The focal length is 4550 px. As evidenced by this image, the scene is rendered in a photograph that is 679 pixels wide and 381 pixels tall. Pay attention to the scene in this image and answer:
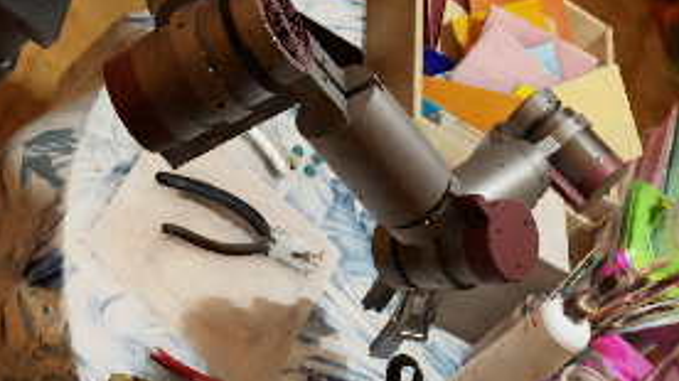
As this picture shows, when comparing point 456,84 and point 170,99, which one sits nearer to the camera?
point 170,99

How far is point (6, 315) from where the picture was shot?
431.8 cm

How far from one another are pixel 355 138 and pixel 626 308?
716mm

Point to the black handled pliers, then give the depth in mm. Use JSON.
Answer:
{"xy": [284, 254], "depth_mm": 4538}

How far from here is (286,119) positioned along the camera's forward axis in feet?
15.402

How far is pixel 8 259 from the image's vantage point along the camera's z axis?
172.58 inches

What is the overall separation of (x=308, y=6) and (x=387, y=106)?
0.955 metres

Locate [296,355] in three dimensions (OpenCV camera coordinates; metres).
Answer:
(-0.042, 0.163, 4.482)

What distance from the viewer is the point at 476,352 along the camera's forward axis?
182.61 inches

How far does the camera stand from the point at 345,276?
4.610 meters

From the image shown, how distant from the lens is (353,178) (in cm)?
391.2

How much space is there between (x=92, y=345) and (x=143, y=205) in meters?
0.214

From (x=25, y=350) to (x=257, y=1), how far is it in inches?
24.29

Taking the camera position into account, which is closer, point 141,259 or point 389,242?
point 389,242

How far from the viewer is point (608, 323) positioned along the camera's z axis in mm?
4582

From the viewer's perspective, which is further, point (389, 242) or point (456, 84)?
point (456, 84)

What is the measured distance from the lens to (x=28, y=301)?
430.9 centimetres

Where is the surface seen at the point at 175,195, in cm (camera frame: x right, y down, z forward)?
(-16.2, 0.5, 449.2)
